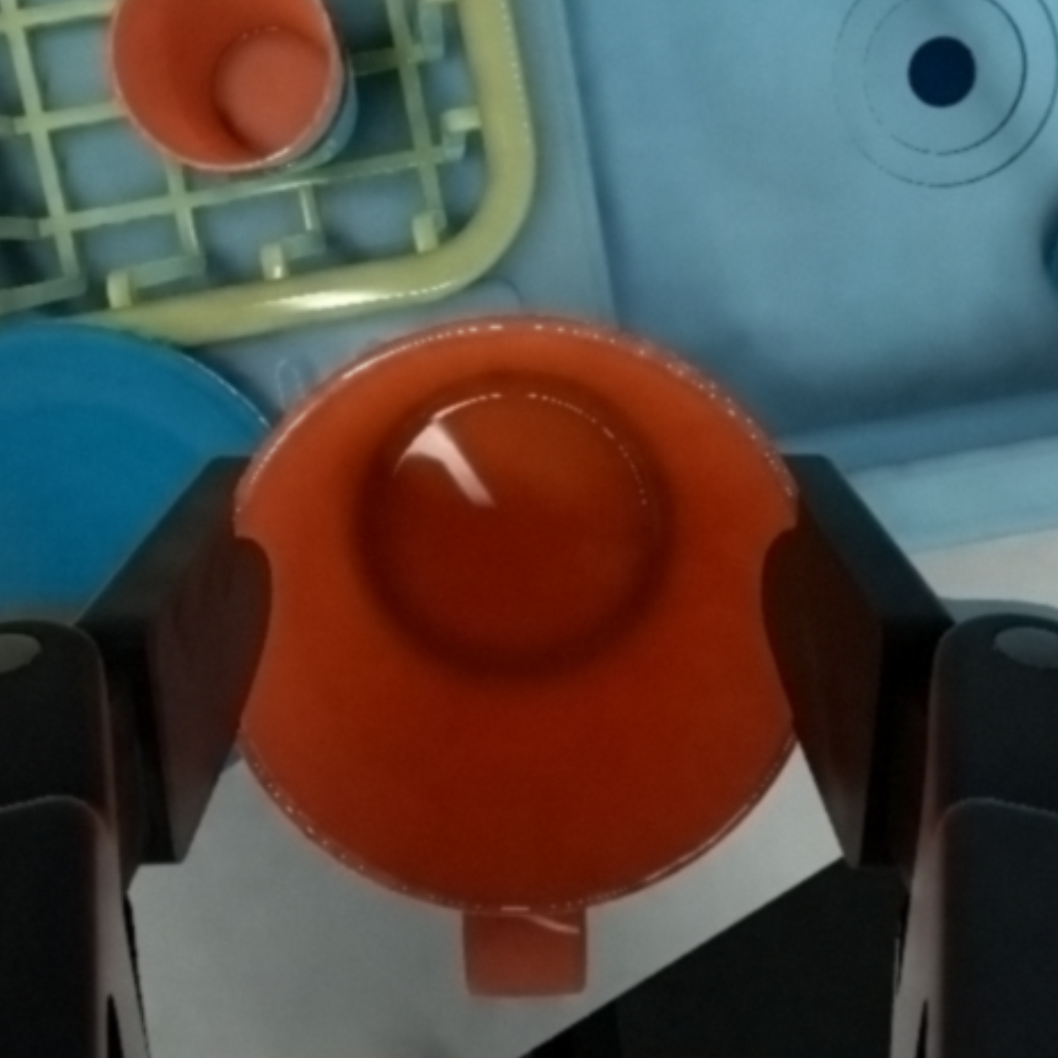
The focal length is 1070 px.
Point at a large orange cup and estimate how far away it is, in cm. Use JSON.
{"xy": [548, 552], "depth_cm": 14.0}
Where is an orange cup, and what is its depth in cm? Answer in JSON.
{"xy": [215, 30], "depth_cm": 22.9}
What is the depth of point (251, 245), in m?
0.272
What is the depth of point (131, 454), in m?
0.214
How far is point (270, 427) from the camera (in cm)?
20.7
